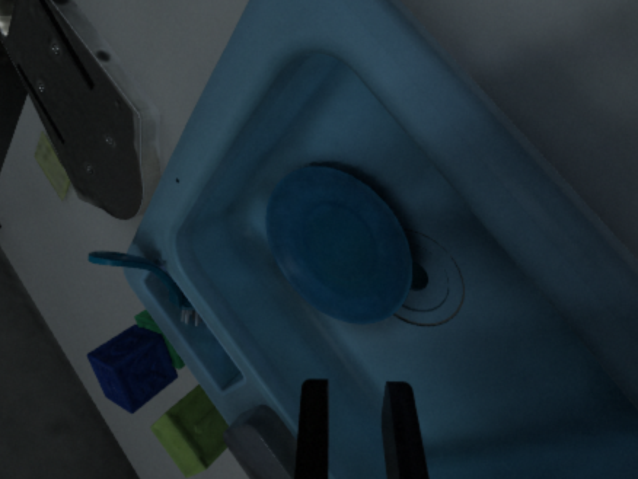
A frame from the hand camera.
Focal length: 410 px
Identify whether the grey metal plate seen at (118,152) is left or right of the gripper in the image.

Left

to reach the blue utensil seen at (181,305) do the jaws go right? Answer yes or no.

No

Does the blue block seen at (124,355) appear on the left or right relative to the tool tip?

Left

